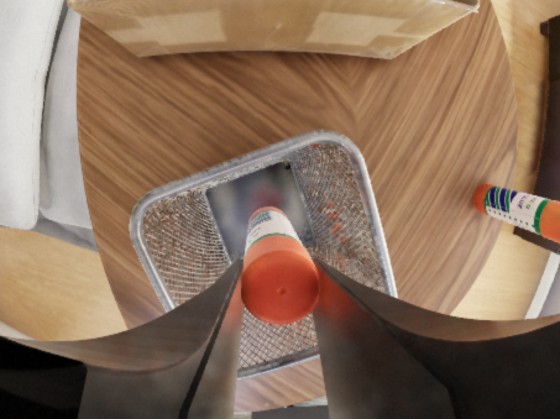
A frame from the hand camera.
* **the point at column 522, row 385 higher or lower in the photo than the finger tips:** lower
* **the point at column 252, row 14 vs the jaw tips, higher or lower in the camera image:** higher
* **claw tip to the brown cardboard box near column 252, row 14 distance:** 4.8in
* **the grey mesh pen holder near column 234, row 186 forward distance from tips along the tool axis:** 4.0in
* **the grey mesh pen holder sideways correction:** left 0.9in
